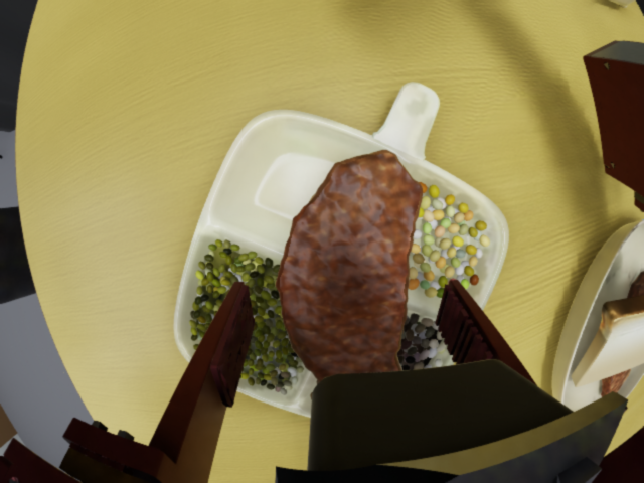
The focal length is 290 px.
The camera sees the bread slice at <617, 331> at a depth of 118 mm.
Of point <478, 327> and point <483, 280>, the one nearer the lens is point <478, 327>.
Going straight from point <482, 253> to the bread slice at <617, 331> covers 134 mm.
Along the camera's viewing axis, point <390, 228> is 124 mm out.
